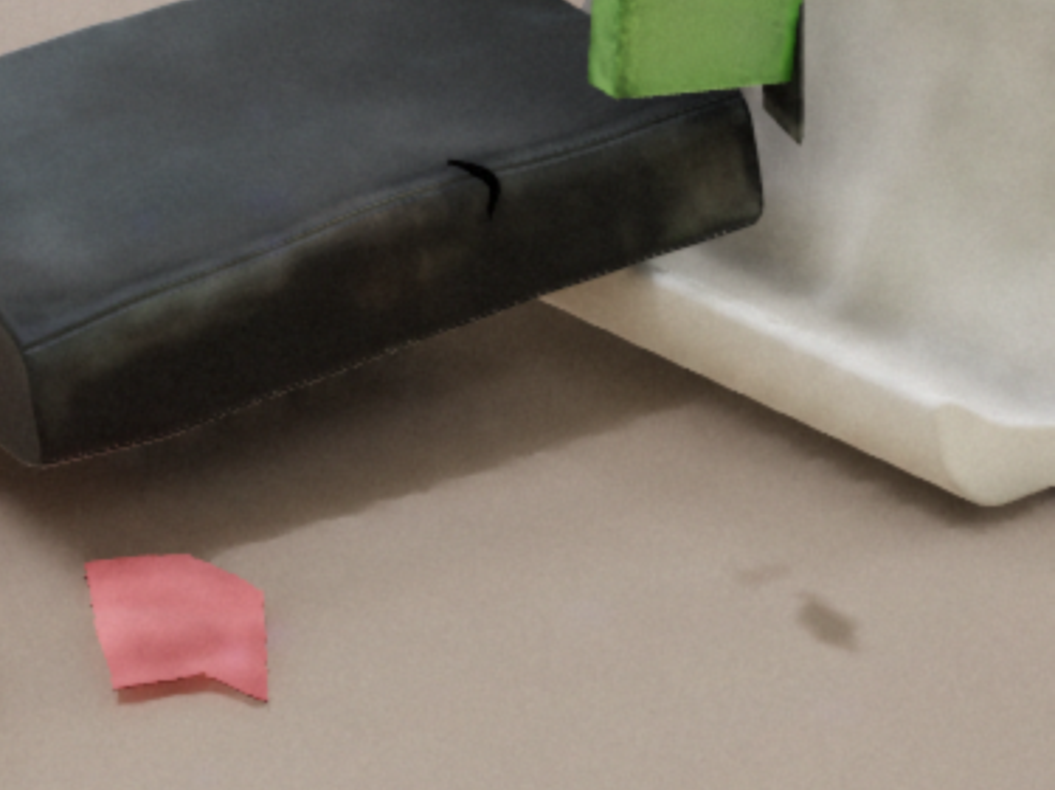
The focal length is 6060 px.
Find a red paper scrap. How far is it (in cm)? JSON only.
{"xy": [170, 625], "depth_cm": 63.2}
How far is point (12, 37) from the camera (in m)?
0.81
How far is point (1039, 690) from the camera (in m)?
0.59
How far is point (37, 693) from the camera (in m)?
0.63
